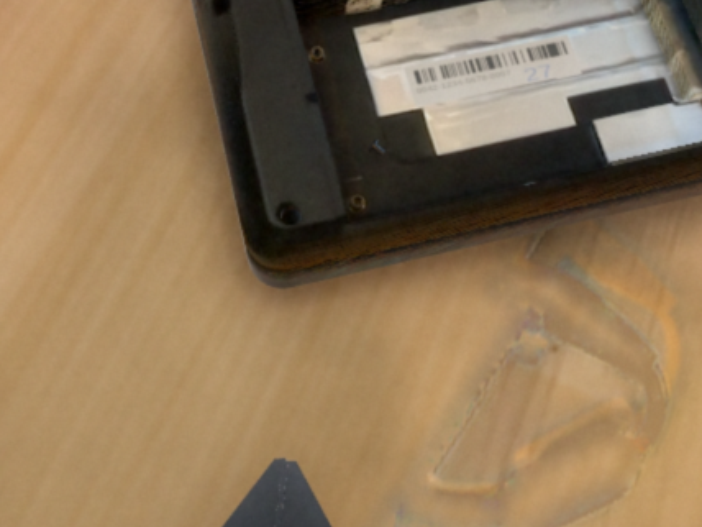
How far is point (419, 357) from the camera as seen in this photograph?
0.166 meters

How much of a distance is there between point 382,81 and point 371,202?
3.8 cm

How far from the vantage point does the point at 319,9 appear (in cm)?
18.2

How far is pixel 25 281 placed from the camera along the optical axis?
165mm

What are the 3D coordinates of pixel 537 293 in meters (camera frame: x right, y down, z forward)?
(0.051, 0.008, 0.174)

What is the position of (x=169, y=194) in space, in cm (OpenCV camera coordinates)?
(-5.2, -2.0, 17.6)

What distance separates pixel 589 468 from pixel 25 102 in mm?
189

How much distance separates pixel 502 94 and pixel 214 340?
0.351 ft

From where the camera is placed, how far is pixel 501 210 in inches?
6.17

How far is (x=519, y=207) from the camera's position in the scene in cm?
15.7

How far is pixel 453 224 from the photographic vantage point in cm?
15.6

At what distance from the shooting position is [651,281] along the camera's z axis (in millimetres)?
178

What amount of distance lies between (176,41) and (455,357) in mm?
127

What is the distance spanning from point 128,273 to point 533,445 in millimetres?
118

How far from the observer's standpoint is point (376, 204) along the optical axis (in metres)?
0.169

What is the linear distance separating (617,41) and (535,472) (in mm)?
126

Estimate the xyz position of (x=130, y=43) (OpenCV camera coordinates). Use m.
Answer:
(-0.068, -0.068, 0.190)

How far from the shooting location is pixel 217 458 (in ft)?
0.507
